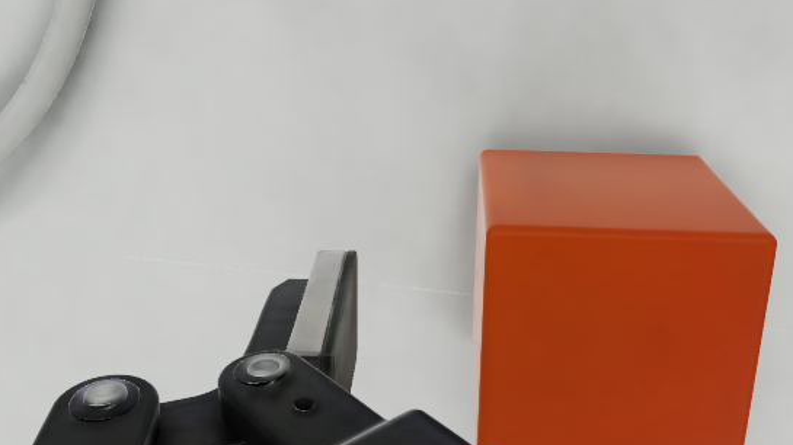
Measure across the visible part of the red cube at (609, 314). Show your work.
Real size ≈ 5.1 cm
Edge pixels: (472, 309), (765, 320)
Apparent size = √((765 - 472)² + (320 - 309)²) = 293 px
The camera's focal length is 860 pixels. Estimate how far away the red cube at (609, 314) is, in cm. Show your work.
Distance from the camera = focal length · real size / apparent size = 860 · 5.1 / 293 = 15.0 cm
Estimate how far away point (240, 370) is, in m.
0.11
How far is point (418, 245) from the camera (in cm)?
20.0
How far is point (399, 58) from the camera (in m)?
0.19
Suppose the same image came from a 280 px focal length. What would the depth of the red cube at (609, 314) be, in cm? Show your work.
Distance from the camera = focal length · real size / apparent size = 280 · 5.1 / 293 = 4.9 cm
